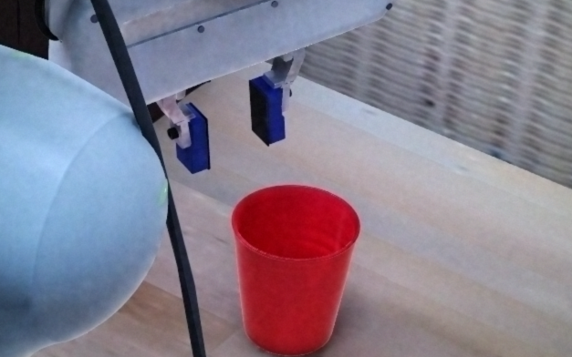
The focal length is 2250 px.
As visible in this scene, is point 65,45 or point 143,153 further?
point 65,45

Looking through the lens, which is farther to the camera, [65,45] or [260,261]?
[260,261]

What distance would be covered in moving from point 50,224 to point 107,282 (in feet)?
0.123

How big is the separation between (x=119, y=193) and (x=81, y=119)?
1.23 inches

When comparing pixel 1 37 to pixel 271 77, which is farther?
pixel 1 37

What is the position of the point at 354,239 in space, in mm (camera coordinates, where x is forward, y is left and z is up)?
(1326, -40, -36)

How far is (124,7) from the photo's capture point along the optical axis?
3.816 feet

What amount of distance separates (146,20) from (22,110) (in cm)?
34.2

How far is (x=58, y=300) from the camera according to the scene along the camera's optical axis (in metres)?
0.843

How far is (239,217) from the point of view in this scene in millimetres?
1348

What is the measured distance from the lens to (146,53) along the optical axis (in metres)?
1.186

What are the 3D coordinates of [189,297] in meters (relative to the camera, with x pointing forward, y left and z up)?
(0.911, 0.039, -0.048)

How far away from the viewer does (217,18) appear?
1200 millimetres

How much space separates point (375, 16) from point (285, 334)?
0.696 ft

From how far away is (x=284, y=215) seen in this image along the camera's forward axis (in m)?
1.375

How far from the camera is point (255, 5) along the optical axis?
120.8 centimetres

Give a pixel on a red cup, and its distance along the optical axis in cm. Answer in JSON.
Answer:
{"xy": [295, 272], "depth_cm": 131.4}

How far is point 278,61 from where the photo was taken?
1.266 meters
